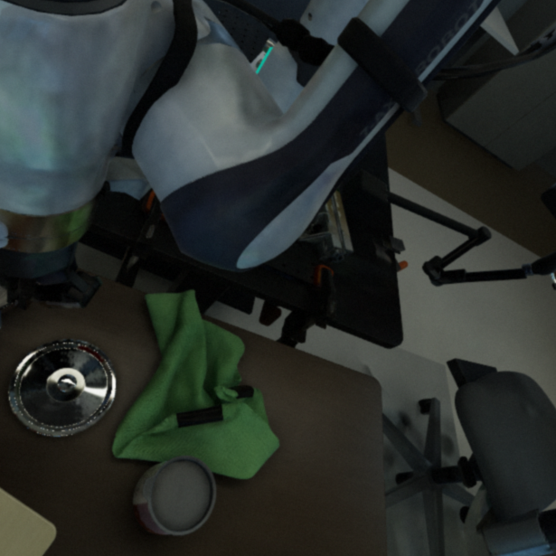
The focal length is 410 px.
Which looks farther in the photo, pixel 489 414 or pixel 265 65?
pixel 489 414

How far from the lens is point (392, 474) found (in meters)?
1.447

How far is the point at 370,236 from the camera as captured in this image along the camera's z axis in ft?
2.519

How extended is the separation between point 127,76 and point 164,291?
1182 millimetres

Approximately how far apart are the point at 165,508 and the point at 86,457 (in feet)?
0.316

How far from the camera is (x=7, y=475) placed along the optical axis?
1.192 ft

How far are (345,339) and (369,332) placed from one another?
1015 millimetres

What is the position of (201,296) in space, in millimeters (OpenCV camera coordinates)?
(-142, 35, 749)

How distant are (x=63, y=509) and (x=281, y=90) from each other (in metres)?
0.601

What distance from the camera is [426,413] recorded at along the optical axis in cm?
163.4

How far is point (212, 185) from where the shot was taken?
209 millimetres

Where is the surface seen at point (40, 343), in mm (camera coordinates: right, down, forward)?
(-249, 69, 424)

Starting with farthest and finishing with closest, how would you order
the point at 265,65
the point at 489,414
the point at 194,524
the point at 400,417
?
1. the point at 400,417
2. the point at 489,414
3. the point at 265,65
4. the point at 194,524

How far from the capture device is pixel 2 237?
245mm

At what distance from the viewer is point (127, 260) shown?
1.781 feet

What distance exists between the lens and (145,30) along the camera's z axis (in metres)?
0.188

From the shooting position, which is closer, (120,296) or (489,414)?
(120,296)
